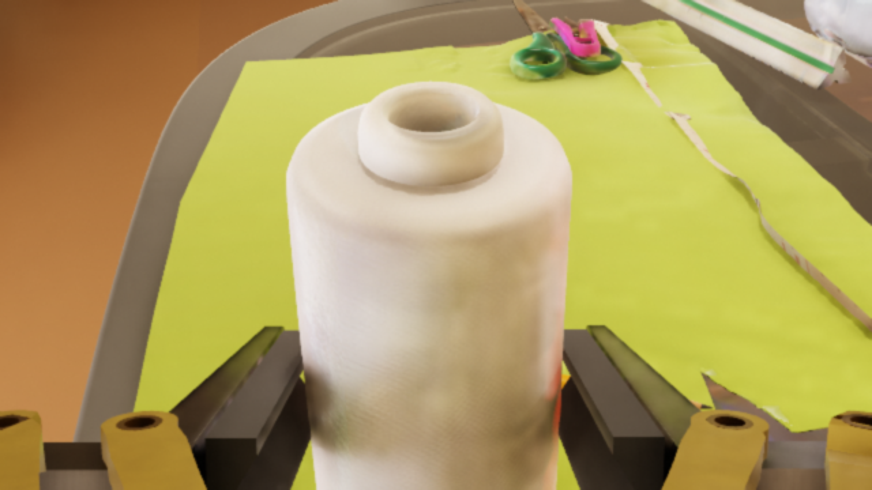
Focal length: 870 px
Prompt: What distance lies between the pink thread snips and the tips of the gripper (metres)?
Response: Roughly 0.41 meters.

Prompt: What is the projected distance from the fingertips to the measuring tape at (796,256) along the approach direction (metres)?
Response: About 0.16 meters, forward only.

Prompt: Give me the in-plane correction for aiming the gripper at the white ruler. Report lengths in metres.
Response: You'd go 0.20 meters to the right and 0.12 meters up.

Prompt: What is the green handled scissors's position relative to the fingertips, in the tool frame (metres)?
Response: Head 0.08 meters to the right, 0.10 meters up and 0.35 meters forward.

